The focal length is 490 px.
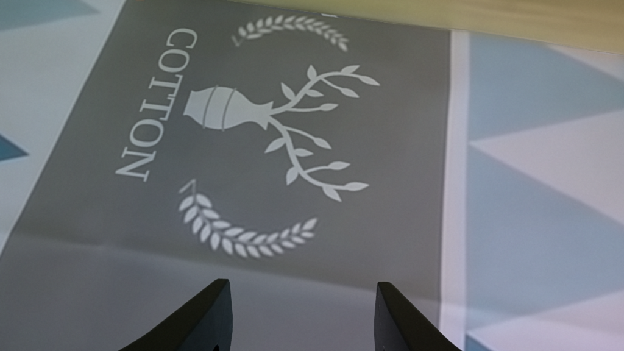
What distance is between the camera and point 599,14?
41.6 centimetres

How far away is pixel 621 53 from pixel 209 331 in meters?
0.491

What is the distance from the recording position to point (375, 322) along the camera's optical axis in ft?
0.372

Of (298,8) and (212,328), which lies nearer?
(212,328)

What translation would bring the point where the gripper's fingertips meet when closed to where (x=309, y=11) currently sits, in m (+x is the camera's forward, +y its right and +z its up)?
(0.348, 0.000, 0.183)

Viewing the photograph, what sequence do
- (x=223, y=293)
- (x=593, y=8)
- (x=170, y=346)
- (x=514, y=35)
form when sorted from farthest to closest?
1. (x=514, y=35)
2. (x=593, y=8)
3. (x=223, y=293)
4. (x=170, y=346)

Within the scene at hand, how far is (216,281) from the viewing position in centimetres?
10.8

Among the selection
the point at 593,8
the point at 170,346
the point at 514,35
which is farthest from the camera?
the point at 514,35

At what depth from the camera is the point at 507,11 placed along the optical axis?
427 millimetres

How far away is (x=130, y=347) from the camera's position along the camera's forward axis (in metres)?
0.074

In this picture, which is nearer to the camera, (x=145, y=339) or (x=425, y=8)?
(x=145, y=339)

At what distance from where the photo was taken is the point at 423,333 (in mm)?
81

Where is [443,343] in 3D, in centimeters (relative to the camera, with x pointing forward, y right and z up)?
(7.7, 2.1, -2.6)

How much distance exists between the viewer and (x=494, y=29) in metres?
0.448

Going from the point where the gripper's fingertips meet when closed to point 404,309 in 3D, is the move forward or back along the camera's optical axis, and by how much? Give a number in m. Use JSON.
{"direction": "back", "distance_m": 0.023}

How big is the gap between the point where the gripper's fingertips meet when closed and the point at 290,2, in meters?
0.391

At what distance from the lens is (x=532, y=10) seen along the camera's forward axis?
1.385ft

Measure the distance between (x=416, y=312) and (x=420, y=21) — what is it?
407 mm

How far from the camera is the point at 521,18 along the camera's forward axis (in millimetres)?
432

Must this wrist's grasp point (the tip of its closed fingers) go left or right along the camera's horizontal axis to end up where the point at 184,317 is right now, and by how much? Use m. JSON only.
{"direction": "left", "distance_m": 0.020}

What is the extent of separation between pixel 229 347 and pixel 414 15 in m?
0.399

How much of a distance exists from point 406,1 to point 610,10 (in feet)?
0.551

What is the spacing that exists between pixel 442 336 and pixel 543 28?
434 mm

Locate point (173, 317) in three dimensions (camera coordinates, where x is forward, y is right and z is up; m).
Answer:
(0.086, -0.024, -0.025)

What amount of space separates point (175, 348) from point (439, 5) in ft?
1.379

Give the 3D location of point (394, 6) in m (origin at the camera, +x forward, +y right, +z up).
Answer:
(0.441, 0.074, 0.151)

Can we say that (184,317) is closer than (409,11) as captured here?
Yes
